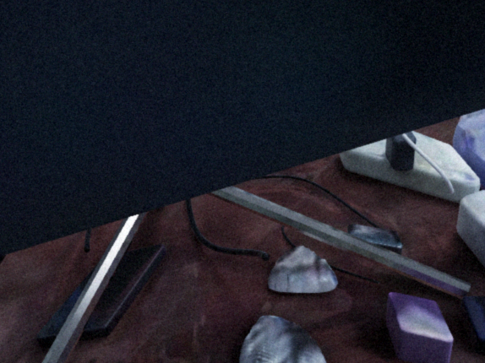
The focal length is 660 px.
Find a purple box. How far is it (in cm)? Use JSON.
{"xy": [405, 316], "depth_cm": 52.9}
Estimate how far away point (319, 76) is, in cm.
48.9
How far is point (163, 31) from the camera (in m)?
0.42
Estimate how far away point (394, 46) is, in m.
0.50
